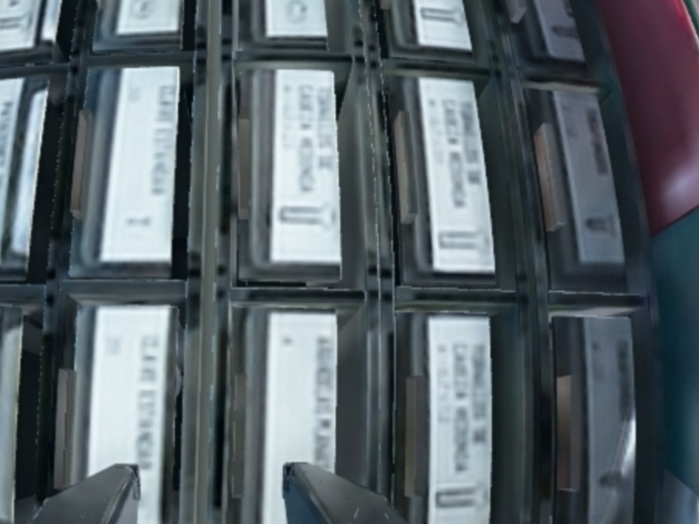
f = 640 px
Q1. Does the spot at [229, 87] sit beyond the 30 cm mark from the camera?
A1. Nope.

Q2. Of the spot at [348, 268] and the spot at [419, 367], which one is farther from the camera? Tell me briefly.
A2. The spot at [348, 268] is the more distant one.

Q3. Estimate the camera's range to the spot at [62, 263]. Tell me briefly.
A3. Around 11.8 cm.

Q4. Depth estimate for the spot at [549, 452], please. Tell me briefly.
A4. The depth is 12.3 cm.

Q5. Does the spot at [336, 303] lie beyond 30 cm of the camera?
A5. Nope.

